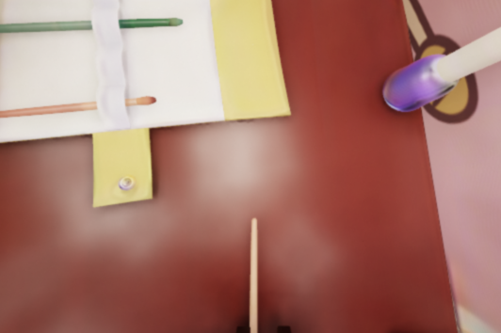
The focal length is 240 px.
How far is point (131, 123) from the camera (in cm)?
14.7
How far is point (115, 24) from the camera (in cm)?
14.8
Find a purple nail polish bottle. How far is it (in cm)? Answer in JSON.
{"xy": [397, 90], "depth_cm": 16.7}
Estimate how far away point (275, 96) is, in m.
0.165
